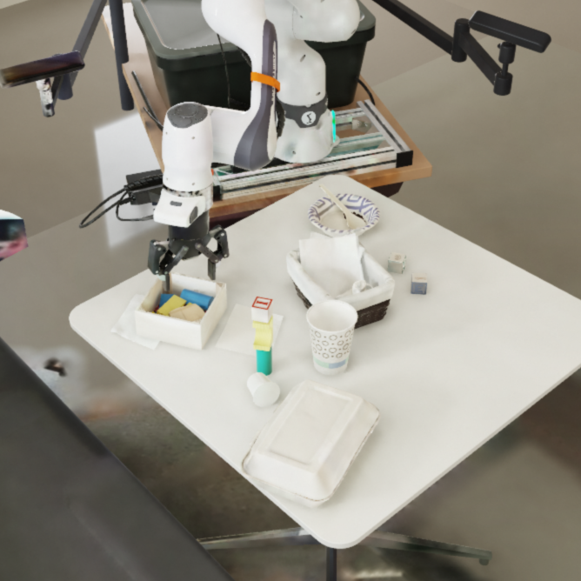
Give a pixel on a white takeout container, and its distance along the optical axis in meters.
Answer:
[282, 455], 1.554 meters

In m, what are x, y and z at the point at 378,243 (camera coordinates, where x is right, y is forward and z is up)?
(0.185, 2.117, 0.100)

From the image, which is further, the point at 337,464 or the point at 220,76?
the point at 220,76

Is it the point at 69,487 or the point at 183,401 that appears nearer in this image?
the point at 183,401

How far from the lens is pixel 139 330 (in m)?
1.871

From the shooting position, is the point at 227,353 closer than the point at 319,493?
No

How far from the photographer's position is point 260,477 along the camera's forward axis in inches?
61.06

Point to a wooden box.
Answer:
[173, 332]

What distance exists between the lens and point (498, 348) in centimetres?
185.8

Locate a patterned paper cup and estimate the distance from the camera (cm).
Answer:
(328, 354), 176.3 cm

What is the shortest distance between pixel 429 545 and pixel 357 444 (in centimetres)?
82.8

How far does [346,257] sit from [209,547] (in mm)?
830

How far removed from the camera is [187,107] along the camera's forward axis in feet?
5.491

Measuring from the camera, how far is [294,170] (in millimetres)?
2311

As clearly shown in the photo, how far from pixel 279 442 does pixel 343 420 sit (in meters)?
0.110

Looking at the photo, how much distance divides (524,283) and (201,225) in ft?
2.213

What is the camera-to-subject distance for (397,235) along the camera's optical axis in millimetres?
2139

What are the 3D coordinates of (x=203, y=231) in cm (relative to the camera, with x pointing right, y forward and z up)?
(-15.5, 176.9, 10.4)

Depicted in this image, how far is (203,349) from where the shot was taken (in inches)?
73.12

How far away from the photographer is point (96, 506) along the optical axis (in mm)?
1901
